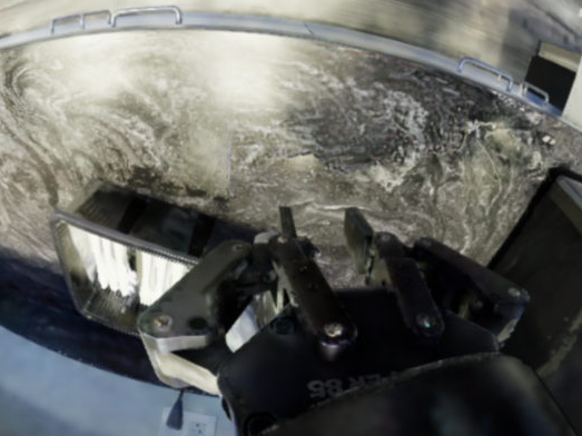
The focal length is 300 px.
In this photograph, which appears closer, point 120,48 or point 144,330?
point 144,330

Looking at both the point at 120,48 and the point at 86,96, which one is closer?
the point at 120,48

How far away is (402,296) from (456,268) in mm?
38

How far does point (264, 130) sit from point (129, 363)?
0.56 metres

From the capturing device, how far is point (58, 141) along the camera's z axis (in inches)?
10.77

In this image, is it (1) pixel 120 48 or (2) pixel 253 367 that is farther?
(1) pixel 120 48

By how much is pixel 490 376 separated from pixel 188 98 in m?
0.28

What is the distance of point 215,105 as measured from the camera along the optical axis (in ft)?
0.84

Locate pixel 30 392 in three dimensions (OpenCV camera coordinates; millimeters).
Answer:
(-565, 400, 397)

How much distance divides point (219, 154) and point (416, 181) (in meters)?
0.21

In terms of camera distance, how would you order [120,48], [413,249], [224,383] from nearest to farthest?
[224,383] → [413,249] → [120,48]

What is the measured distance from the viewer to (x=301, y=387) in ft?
0.21

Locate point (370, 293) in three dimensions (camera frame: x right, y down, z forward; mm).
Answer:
(27, 26, 98)

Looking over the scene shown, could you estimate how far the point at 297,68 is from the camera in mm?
235

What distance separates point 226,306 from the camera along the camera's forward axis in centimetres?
10.2

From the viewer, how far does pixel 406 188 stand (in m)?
0.32

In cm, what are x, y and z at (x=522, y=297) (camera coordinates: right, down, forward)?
(8.5, 3.0, 8.4)

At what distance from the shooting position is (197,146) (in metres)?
0.28

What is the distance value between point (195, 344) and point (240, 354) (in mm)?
14

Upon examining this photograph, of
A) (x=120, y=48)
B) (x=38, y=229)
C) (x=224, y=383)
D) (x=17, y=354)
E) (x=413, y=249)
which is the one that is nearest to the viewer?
(x=224, y=383)

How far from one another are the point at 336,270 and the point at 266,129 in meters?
0.22

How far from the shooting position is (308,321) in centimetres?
7.5

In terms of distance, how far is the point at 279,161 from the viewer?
296 millimetres
